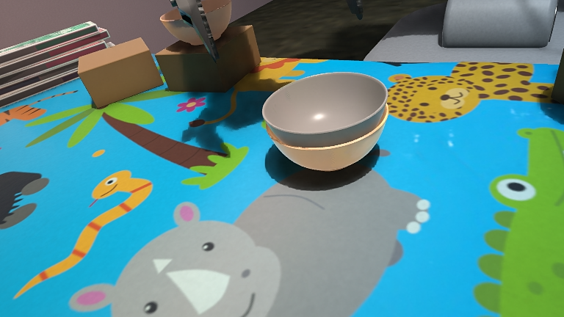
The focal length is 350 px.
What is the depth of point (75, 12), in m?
1.69
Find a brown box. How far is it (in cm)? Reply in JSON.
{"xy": [122, 63], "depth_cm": 40.3}
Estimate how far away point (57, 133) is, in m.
0.38
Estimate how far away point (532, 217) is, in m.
0.17
